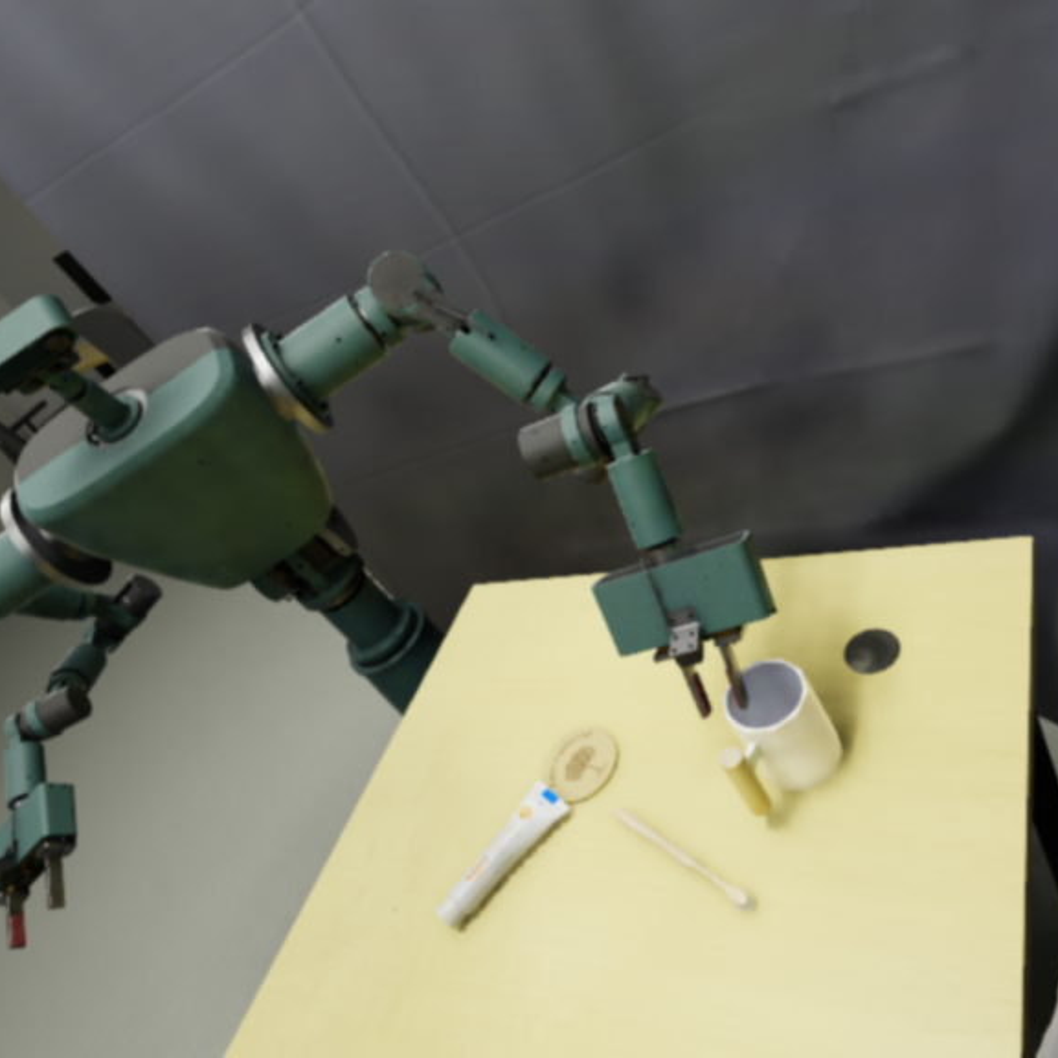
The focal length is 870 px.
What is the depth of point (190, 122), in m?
1.365
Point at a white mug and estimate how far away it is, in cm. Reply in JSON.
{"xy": [798, 759], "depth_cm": 81.4}
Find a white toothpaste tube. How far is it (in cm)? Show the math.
Location: (474, 884)
Opposite edges: (453, 900), (554, 793)
Span in pixels = √((554 − 453)² + (900 − 793)²) = 147 px
Real span ≈ 15.3 cm
Depth = focal length × real span / span in pixels = 870 × 15.3 / 147 = 90.6 cm
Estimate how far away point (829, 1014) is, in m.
0.696
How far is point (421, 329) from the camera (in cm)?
119.9
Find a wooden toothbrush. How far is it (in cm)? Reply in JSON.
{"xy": [669, 847], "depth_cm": 85.9}
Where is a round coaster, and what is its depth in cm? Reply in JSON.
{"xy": [577, 781], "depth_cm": 98.6}
